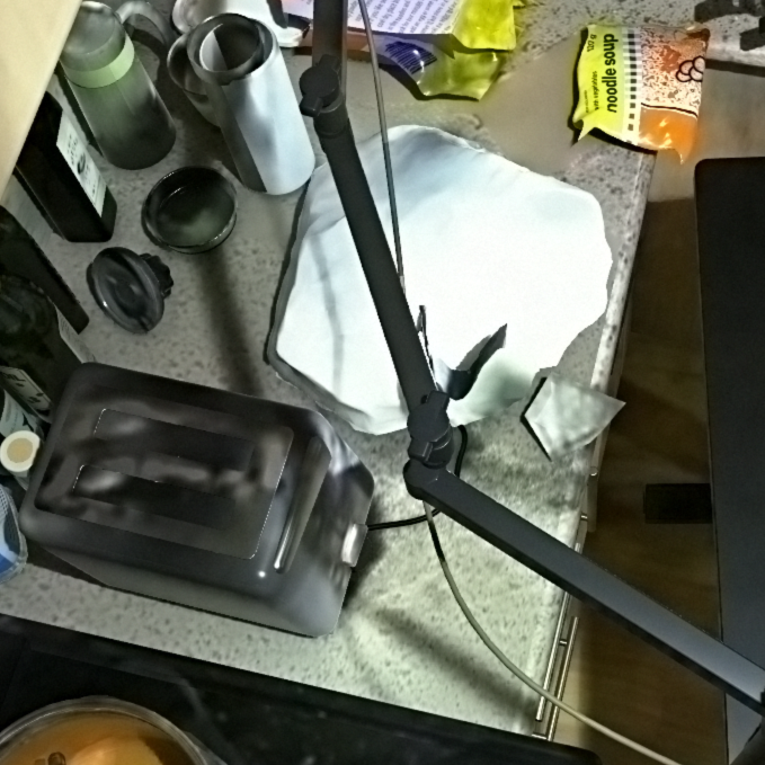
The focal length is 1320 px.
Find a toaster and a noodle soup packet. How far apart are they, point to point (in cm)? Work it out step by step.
Toaster: at (139, 494), depth ~ 112.3 cm
Noodle soup packet: at (656, 109), depth ~ 136.9 cm
Gap in the image plane ~ 62.5 cm
Depth gap = 136.9 - 112.3 = 24.6 cm
Straight-line distance = sqrt(gap in the image plane**2 + depth gap**2) = sqrt(62.5**2 + 24.6**2) = 67.2 cm
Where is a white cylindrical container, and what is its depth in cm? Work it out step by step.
Position in the image: (247, 54)
Edges: (216, 119), (291, 86)
Span in pixels = sqrt((291 - 216)**2 + (119 - 86)**2) = 82 px
Real span ~ 8.2 cm
Distance from the camera = focal length * real span / span in pixels = 1320 * 8.2 / 82 = 132.0 cm
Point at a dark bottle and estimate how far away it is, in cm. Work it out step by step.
Position in the image: (58, 177)
Edges: (32, 192), (91, 158)
Span in pixels = sqrt((91 - 32)**2 + (192 - 158)**2) = 68 px
Real span ~ 6.9 cm
Distance from the camera = focal length * real span / span in pixels = 1320 * 6.9 / 68 = 133.9 cm
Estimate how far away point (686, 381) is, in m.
2.241
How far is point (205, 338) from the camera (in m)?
1.374
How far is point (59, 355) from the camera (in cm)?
124.1
